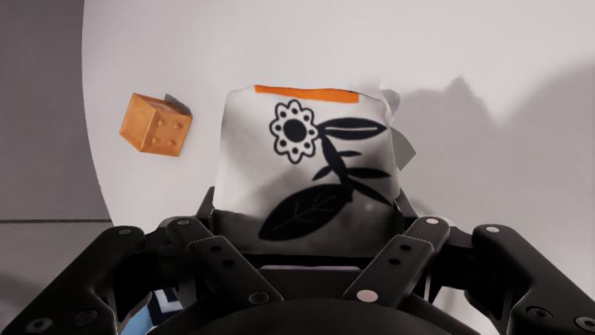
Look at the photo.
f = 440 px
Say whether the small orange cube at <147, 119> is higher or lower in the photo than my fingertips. higher
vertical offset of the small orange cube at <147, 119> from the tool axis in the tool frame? down by 26 millimeters
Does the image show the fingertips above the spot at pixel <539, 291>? yes
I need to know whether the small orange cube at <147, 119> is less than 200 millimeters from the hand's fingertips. no
